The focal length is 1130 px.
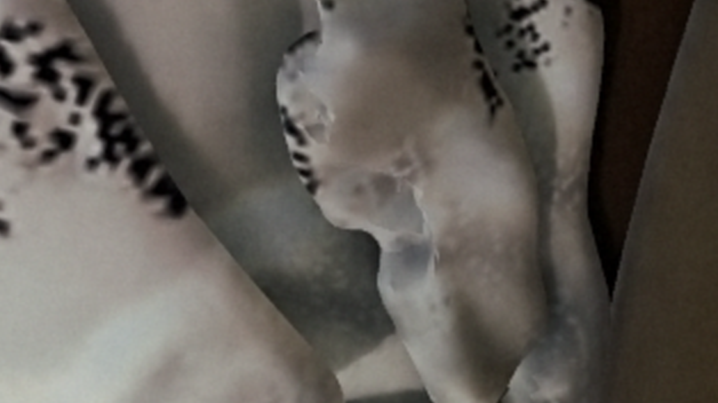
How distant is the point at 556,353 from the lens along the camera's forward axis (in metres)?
0.18

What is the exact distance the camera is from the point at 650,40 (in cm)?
18.7

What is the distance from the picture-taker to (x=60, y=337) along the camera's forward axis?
12.1cm

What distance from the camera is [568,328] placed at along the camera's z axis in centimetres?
17.9

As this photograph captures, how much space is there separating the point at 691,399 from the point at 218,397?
0.191ft

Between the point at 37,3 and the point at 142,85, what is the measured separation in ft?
0.14

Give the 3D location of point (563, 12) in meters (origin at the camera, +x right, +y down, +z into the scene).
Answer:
(0.030, -0.028, 0.166)

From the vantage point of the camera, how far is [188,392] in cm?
13.0

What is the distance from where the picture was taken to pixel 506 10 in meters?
0.16

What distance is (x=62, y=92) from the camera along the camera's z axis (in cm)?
11.5

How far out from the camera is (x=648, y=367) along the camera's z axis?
16.1 cm

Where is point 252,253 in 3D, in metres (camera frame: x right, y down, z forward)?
(-0.016, 0.007, 0.165)

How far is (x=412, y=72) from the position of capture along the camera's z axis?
13.5cm

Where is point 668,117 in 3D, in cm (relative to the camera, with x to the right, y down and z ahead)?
(4.6, -1.3, 17.2)
